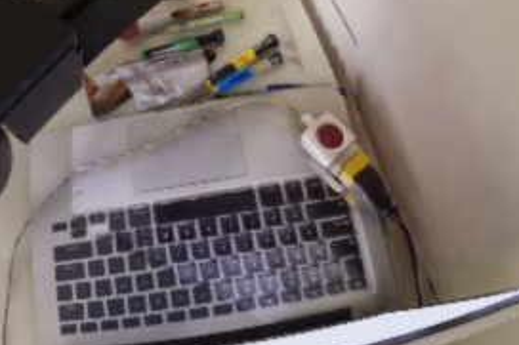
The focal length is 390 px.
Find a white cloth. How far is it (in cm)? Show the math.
Pixel: (155, 82)
Opposite edges: (133, 96), (205, 68)
Size in the image = sqrt((205 - 133)**2 + (96 - 68)**2) = 77 px
Real size ~ 8.4 cm
Distance from the camera = focal length * real size / size in the image = 390 * 8.4 / 77 = 42.5 cm
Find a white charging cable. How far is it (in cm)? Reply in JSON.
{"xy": [308, 117], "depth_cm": 34.7}
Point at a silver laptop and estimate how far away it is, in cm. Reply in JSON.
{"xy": [203, 210], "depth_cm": 34.8}
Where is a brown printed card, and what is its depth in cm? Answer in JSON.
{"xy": [123, 94], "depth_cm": 41.0}
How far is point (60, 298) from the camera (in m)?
0.332
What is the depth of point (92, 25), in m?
0.285
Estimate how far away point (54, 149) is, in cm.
37.8
